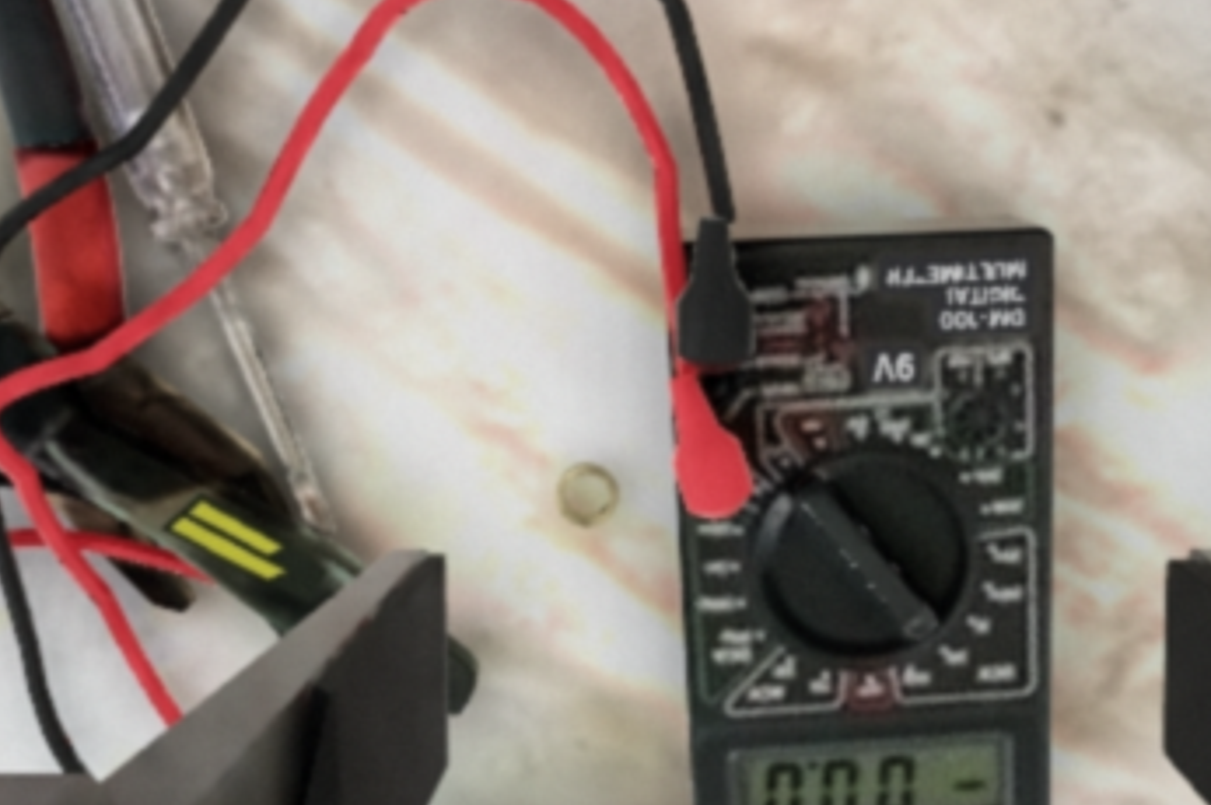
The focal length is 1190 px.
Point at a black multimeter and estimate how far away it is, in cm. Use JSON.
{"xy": [803, 502], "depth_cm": 20.8}
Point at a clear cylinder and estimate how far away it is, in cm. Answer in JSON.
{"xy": [106, 36], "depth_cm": 20.6}
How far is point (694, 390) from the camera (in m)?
0.194
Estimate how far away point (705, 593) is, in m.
0.215
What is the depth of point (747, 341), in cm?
19.1
